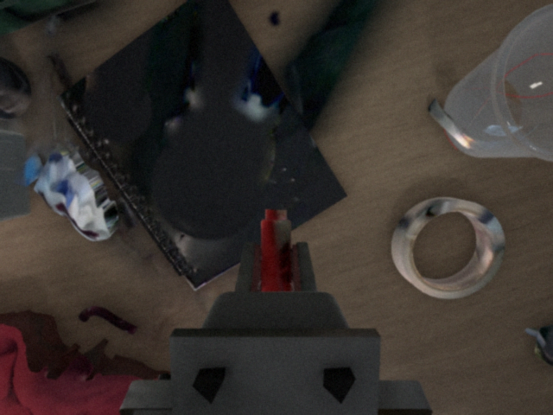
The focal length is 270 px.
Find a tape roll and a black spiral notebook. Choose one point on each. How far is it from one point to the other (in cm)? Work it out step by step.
Tape roll: at (479, 273), depth ≈ 26.9 cm
Black spiral notebook: at (196, 156), depth ≈ 26.6 cm
Difference across the image ≈ 30.5 cm
Depth difference = 26.9 − 26.6 = 0.3 cm
Total distance = √(difference across the image² + depth difference²) = √(30.5² + 0.3²) = 30.5 cm
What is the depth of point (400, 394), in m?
0.063
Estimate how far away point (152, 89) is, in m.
0.258
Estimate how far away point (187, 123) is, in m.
0.262
